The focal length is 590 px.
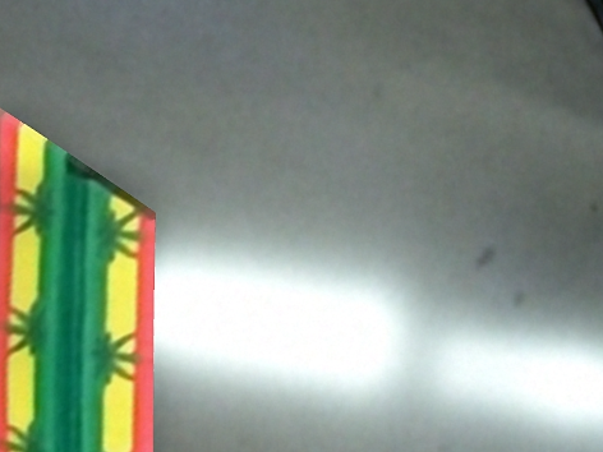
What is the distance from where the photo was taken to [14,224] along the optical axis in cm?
14.7

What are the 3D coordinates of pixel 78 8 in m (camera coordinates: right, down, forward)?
(-0.063, -0.068, 0.162)

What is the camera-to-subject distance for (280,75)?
171 mm

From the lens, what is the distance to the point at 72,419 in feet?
0.470

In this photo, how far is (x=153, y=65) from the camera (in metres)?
0.164

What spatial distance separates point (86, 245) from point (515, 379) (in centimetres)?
13.4

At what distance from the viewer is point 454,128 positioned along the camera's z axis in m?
0.180

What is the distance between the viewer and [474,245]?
176 mm

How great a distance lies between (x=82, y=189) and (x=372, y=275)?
0.276 ft

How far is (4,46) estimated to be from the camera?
156 mm

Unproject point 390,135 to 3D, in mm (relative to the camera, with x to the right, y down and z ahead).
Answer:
(27, -27, 175)

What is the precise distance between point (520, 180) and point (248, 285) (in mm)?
94

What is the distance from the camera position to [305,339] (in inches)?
6.36

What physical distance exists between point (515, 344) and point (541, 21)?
0.112 m

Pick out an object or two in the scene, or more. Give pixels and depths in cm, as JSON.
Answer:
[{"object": "green red yellow patterned strip", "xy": [64, 238], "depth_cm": 14.9}]
